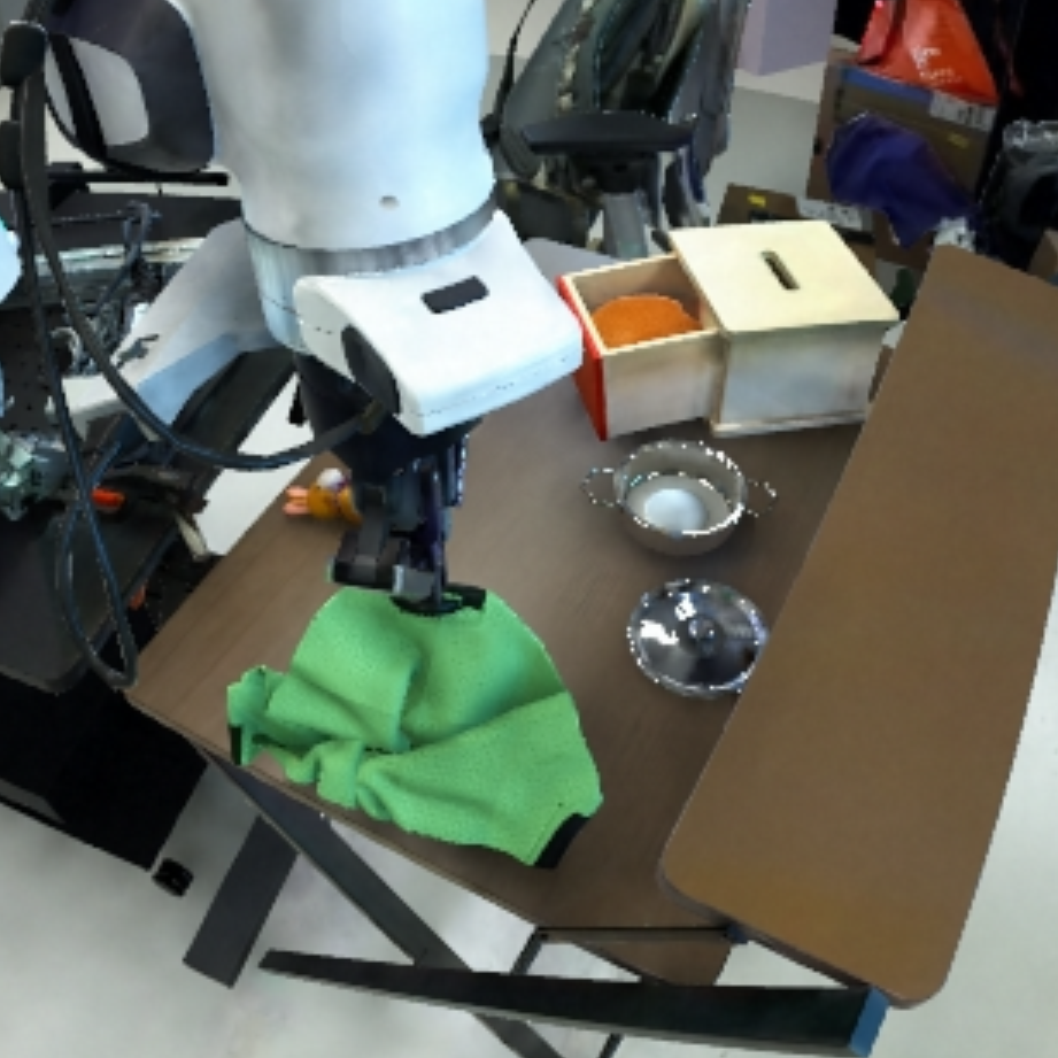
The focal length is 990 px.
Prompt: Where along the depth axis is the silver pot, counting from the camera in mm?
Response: 727

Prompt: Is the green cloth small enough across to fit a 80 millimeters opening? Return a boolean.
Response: false

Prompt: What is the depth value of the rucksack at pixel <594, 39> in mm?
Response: 1213

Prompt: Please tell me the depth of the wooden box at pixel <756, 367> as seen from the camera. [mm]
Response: 718

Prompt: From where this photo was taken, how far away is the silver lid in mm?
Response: 662

